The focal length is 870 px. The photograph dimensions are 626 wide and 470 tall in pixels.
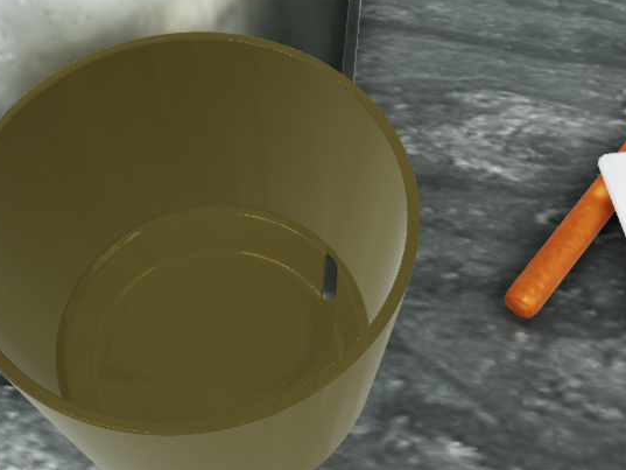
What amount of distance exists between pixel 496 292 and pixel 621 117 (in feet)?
0.316

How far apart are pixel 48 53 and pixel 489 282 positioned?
16.7 centimetres

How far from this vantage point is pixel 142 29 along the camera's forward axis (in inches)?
9.05

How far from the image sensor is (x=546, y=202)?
32.3 centimetres

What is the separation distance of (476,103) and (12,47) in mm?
191

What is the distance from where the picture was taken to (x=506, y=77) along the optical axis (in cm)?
35.3

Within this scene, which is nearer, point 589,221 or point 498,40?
point 589,221

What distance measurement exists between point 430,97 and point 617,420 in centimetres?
14.1

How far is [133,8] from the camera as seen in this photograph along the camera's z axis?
225 millimetres

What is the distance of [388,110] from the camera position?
34.4 centimetres

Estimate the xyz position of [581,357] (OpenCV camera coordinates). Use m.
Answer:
(0.089, 0.041, 0.292)

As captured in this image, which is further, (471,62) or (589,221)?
(471,62)

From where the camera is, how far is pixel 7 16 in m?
0.215

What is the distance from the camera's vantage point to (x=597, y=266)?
30.9 centimetres

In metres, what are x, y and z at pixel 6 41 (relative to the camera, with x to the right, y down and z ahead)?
(-0.079, -0.050, 0.218)

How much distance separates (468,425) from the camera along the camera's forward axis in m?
0.279

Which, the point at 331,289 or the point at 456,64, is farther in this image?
the point at 456,64

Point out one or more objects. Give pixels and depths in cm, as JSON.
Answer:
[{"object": "orange rod", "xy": [564, 240], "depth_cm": 30.0}]
